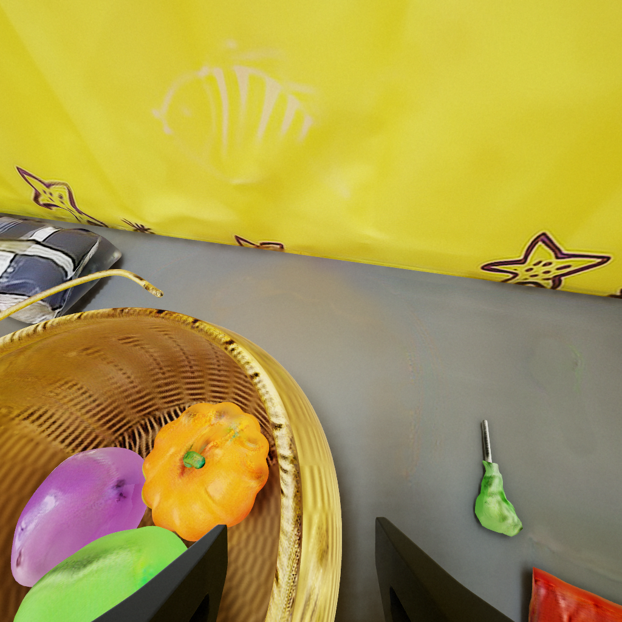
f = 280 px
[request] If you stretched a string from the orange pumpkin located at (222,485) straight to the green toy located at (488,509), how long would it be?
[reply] I get 18.1cm.
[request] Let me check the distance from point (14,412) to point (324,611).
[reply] Just about 22.9cm.
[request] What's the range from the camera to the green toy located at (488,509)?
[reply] Estimated at 19.2cm.
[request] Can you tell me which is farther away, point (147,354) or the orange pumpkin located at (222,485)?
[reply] The farther one is point (147,354).
